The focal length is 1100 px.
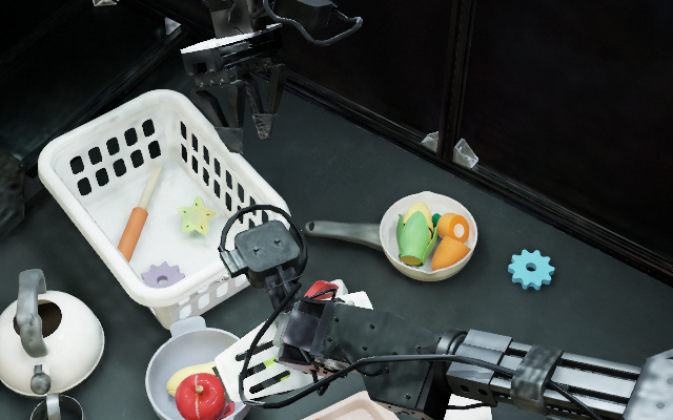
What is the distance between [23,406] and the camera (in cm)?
120.0

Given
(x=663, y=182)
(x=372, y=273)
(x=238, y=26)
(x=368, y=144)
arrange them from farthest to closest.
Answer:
1. (x=368, y=144)
2. (x=372, y=273)
3. (x=663, y=182)
4. (x=238, y=26)

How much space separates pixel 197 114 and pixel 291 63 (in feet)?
0.758

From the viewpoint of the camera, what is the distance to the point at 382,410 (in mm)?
1181

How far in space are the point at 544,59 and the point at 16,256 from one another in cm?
66.7

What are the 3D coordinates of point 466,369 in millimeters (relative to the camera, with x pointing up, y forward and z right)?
(-111, 764, 91)

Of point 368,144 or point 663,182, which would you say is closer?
point 663,182

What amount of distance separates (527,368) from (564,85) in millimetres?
550

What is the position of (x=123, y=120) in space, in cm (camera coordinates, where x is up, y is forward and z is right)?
(10.9, 132.5, -25.8)

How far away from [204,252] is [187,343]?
14.8 cm

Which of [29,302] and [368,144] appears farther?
[368,144]

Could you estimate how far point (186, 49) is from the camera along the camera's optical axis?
1.064 meters

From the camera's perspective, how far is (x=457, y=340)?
777 millimetres

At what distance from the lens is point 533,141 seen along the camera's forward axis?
1306 millimetres

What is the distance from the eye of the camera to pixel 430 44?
1301 mm

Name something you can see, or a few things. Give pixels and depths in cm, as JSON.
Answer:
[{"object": "blue gear", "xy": [521, 260], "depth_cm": 130.6}, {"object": "orange toy", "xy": [452, 254], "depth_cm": 127.9}, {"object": "white kettle", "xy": [65, 357], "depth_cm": 117.8}]

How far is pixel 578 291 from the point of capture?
1.291 metres

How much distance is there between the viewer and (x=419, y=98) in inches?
54.33
